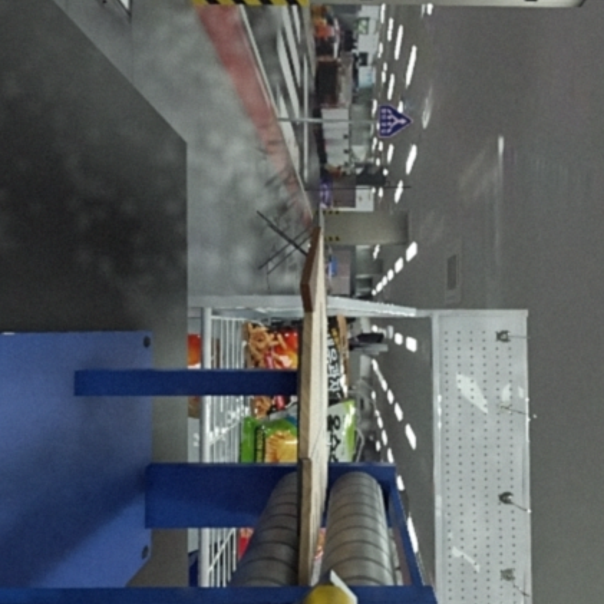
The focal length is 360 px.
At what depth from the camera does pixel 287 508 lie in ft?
0.785

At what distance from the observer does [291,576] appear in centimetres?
17.9

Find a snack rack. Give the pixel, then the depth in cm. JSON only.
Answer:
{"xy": [441, 492], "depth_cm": 64.8}

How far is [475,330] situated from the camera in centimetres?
66.5

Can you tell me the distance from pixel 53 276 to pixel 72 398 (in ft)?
0.249

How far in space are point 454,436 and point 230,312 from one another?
1.630 ft

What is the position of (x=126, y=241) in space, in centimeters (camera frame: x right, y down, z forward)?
(-13.6, -4.7, 32.4)

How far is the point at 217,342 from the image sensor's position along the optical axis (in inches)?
28.74

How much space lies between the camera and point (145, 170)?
13.97 inches

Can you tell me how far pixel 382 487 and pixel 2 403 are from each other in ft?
0.836

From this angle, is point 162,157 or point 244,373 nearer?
point 244,373

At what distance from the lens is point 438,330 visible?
26.28 inches

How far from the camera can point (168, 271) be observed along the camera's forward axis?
1.277 ft

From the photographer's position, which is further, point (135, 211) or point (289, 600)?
point (135, 211)

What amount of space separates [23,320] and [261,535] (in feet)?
0.596

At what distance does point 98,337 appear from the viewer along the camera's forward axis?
10.74 inches

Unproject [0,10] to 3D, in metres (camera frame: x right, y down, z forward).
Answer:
(-0.151, -0.149, 0.226)

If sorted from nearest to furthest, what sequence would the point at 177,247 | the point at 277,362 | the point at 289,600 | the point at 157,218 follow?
the point at 289,600 < the point at 157,218 < the point at 177,247 < the point at 277,362
